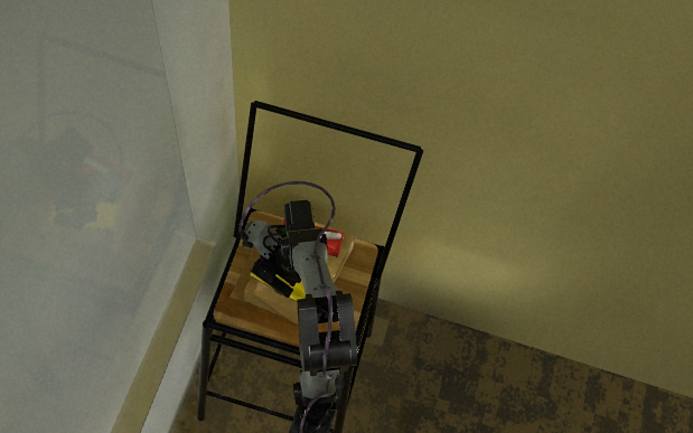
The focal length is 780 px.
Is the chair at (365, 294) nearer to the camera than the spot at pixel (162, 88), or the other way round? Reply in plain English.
Closer: the spot at pixel (162, 88)

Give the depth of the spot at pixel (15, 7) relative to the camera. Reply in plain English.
The spot at pixel (15, 7) sits about 77 centimetres away.

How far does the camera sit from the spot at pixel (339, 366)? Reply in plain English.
It's 130 centimetres away.

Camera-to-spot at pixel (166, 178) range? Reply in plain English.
I'd estimate 144 centimetres.

